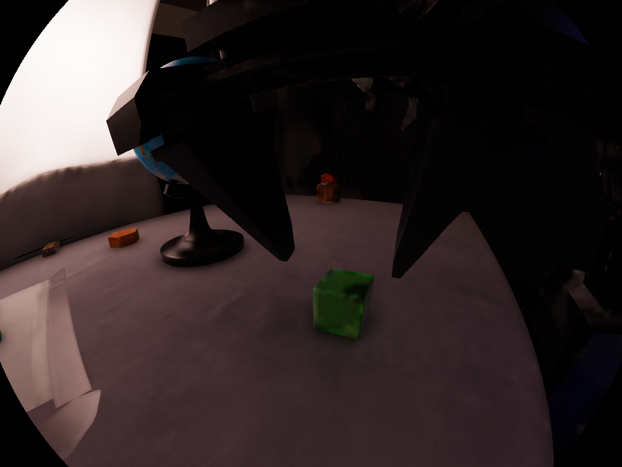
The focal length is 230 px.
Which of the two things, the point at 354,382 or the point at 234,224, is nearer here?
the point at 354,382

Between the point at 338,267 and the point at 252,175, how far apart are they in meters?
0.134

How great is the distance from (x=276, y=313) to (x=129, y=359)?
0.095m

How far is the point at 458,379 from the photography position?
0.077 m

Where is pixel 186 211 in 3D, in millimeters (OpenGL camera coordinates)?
(-283, 49, -474)

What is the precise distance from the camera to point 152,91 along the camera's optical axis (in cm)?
6.0

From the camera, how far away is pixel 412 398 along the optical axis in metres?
0.074

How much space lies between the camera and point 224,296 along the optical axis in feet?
0.511

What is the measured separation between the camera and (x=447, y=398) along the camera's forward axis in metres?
0.069

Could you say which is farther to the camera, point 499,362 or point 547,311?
point 547,311

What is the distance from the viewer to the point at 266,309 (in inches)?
5.60

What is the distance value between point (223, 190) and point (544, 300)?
0.329 m

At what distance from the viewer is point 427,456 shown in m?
0.046

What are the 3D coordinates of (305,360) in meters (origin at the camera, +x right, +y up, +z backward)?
(-0.003, -0.062, -0.101)

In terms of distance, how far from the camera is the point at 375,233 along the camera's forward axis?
29.5 centimetres

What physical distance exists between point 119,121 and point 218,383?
120mm

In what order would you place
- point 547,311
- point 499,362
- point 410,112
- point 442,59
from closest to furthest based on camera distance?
point 442,59
point 499,362
point 547,311
point 410,112
